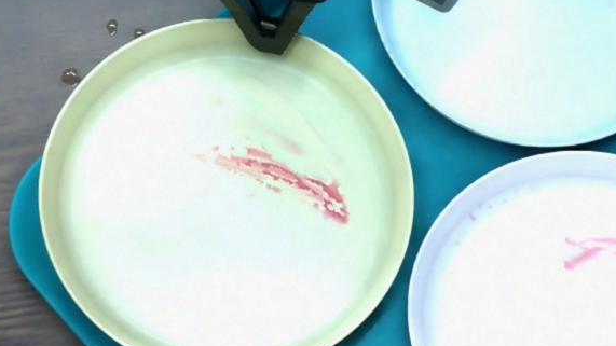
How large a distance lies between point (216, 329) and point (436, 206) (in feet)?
0.481

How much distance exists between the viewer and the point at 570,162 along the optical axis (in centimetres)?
65.4

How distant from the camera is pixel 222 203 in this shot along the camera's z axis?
24.03 inches

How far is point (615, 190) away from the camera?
25.97 inches

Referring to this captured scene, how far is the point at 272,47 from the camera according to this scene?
0.623 meters

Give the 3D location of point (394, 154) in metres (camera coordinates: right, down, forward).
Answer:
(0.044, -0.009, 0.617)

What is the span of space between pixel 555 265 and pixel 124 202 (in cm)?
22.8

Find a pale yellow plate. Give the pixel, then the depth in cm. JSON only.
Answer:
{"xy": [242, 166], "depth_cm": 61.7}

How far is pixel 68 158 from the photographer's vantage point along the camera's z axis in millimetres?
608

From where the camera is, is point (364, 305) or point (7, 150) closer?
point (364, 305)

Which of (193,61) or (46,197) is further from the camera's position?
(193,61)

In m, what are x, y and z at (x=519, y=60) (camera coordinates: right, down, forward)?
(0.120, -0.064, 0.686)

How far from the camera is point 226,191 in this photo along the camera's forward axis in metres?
0.612

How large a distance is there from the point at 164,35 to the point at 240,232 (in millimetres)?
108

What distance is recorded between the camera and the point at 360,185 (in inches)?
24.48

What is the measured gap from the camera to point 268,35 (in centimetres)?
61.8

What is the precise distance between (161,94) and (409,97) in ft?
0.475

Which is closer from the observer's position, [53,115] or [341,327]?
[341,327]
